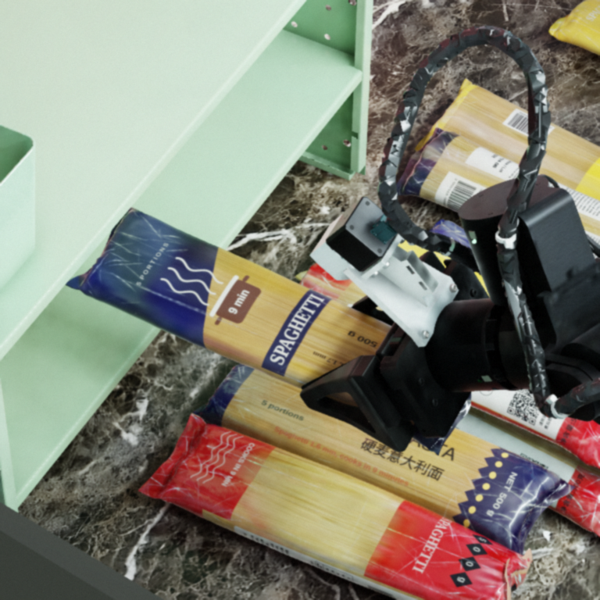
How distant is the red ended pasta bag at (x=369, y=544) from the spot at pixel (x=111, y=25) (m)?
They're about 0.40 metres apart.
Let me know the depth of the red ended pasta bag at (x=369, y=544). (in m)
Looks like 1.59 metres.
Say the depth of the spot at pixel (x=365, y=151). (in m)
Depth: 1.86 metres.
In this image, is the spot at pixel (x=110, y=68) over 3 metres away from the camera? Reply YES or NO.
NO.
depth of the spot at pixel (x=289, y=262)
(in m)
1.82 metres from the camera.
